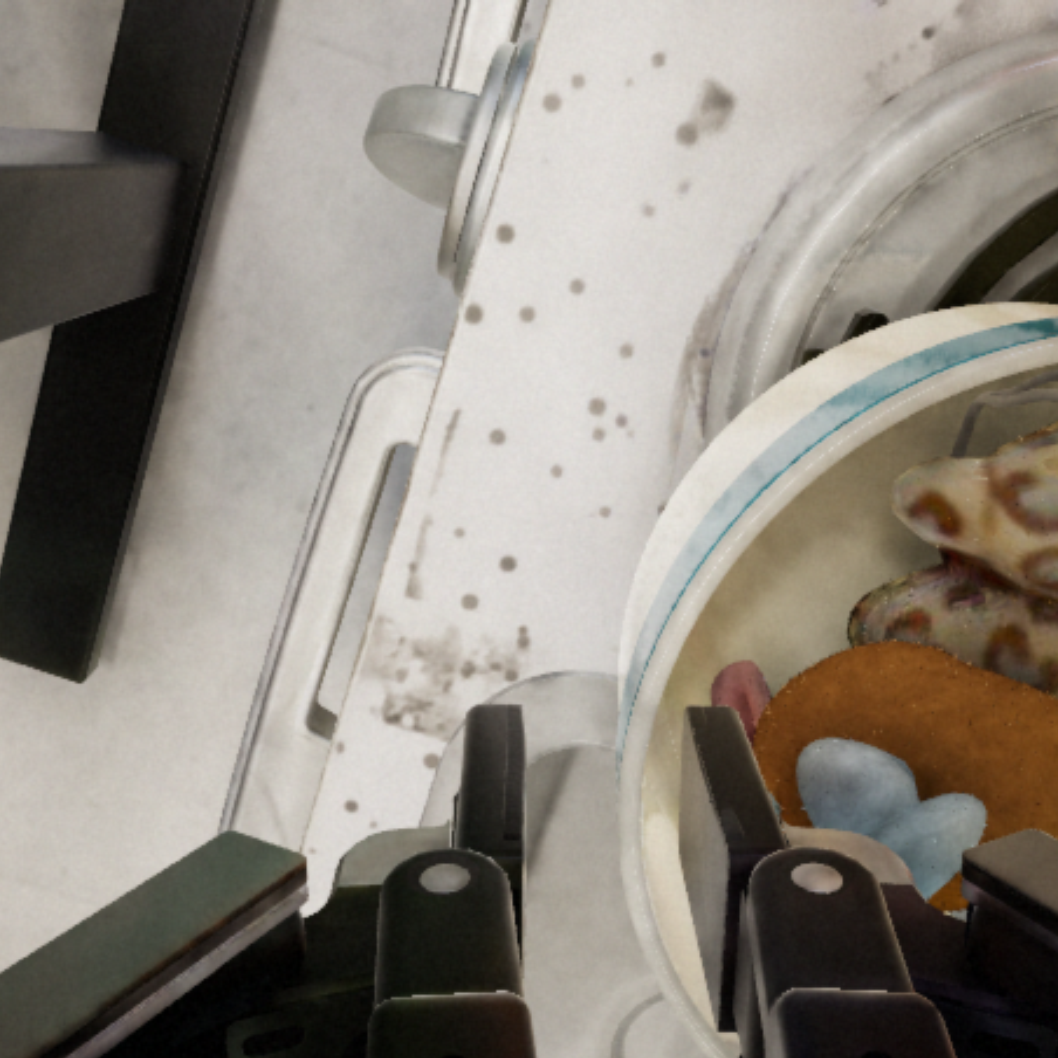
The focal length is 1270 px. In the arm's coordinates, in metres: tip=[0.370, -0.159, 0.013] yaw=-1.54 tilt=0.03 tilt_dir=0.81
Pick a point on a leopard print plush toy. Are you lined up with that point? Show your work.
Leopard print plush toy: pixel (1047, 544)
Spot straight below the gripper: (591, 573)
Offset right in the image ≈ 0.060 m
Offset up in the image ≈ 0.024 m
Image right, in the arm's axes = (cos(yaw), sin(yaw)) = (cos(-1.54), sin(-1.54)) = (0.031, -1.000)
Image up, in the arm's axes = (-sin(yaw), cos(yaw)) = (1.000, 0.031)
Move = offset right × image right + offset up × image up = 0.060 × (0.031, -1.000) + 0.024 × (1.000, 0.031) = (0.026, -0.059) m
Goal = tip + move = (0.370, -0.159) + (0.026, -0.059) = (0.396, -0.218) m
Length of the move = √(0.026² + (-0.059)²) = 0.064 m
Lined up (within 0.02 m)? 0.064 ≥ 0.02, so no
